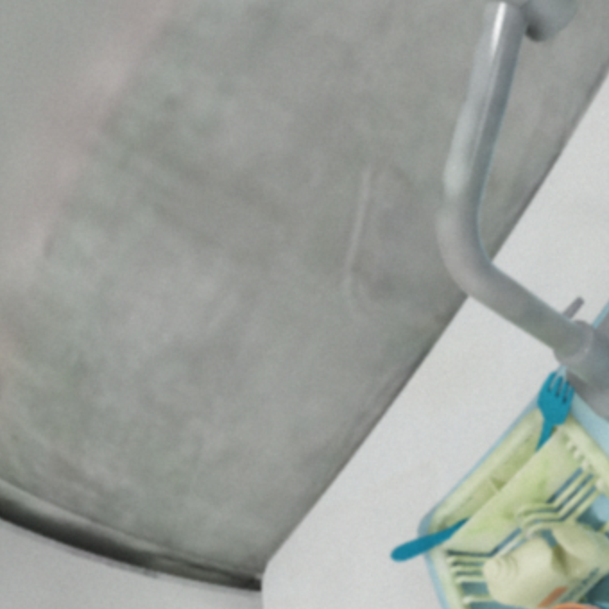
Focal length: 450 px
<question>So is pixel column 269, row 513 further from the camera than 62 inches, would you say? (yes/no)</question>
<answer>No</answer>
<question>am i right that pixel column 147, row 463 is further from camera than pixel column 145, row 174
(yes/no)</question>
<answer>Yes</answer>
<question>Distance from pixel column 591, row 122 to pixel column 36, row 128 (inches)?</question>
<answer>26</answer>
<question>Estimate the camera's range to pixel column 201, row 588. [inches]</question>
<answer>25</answer>
<question>Is pixel column 36, row 128 set back farther from the camera than pixel column 563, row 332? (yes/no)</question>
<answer>Yes</answer>
<question>What's the length of the vector from pixel column 145, row 174 to pixel column 201, row 588 (inches)?</question>
<answer>25</answer>
<question>Camera distance of pixel column 591, row 122 (inches)?</question>
<answer>18</answer>
